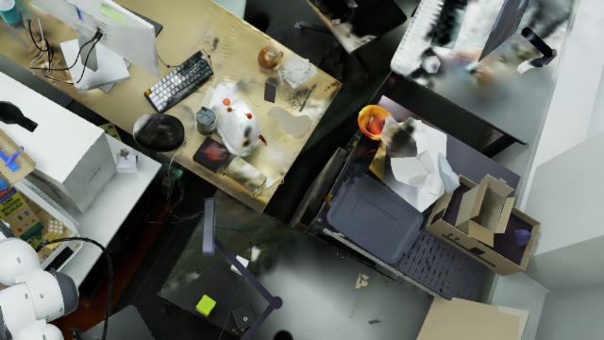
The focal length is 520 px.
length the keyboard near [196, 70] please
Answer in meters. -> about 0.32 m
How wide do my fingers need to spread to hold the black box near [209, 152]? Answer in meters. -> about 0.12 m
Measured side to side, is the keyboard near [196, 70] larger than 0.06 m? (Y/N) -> Y
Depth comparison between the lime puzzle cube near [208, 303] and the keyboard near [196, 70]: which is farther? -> the keyboard
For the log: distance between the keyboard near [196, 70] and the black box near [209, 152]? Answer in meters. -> about 0.41 m
